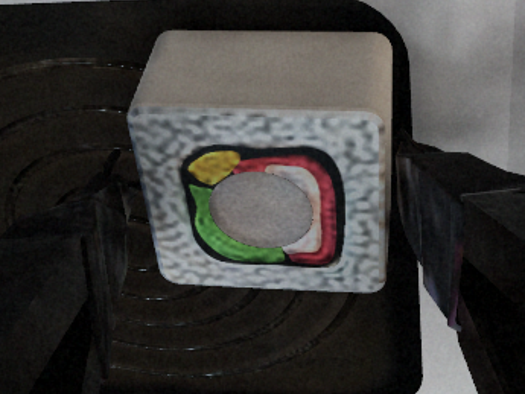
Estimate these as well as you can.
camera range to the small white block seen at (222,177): 5 inches
